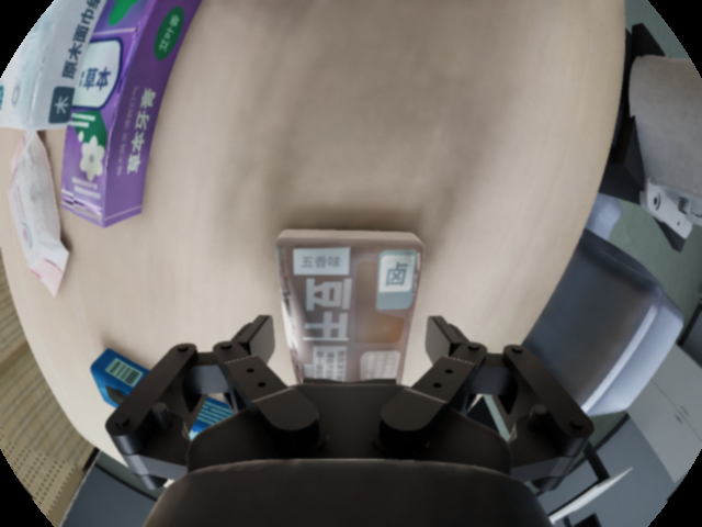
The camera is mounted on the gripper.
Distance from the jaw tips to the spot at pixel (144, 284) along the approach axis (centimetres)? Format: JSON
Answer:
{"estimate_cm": 3.2}
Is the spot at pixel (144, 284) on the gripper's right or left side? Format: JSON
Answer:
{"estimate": "left"}
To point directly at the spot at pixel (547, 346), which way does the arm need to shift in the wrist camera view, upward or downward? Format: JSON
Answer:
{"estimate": "down"}
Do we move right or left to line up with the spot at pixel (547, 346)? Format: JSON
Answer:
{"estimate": "right"}
